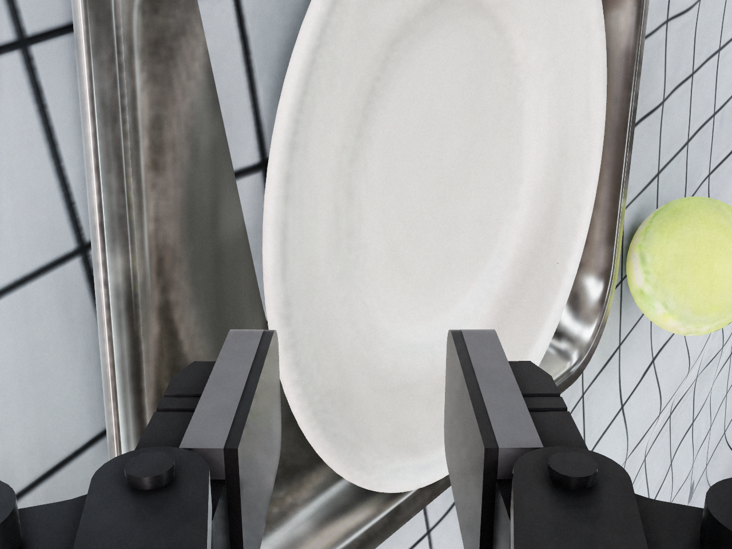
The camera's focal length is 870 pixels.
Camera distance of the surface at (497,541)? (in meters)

0.098 meters

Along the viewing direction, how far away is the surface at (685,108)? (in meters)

0.467 meters

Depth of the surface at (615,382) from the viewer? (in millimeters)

456 millimeters

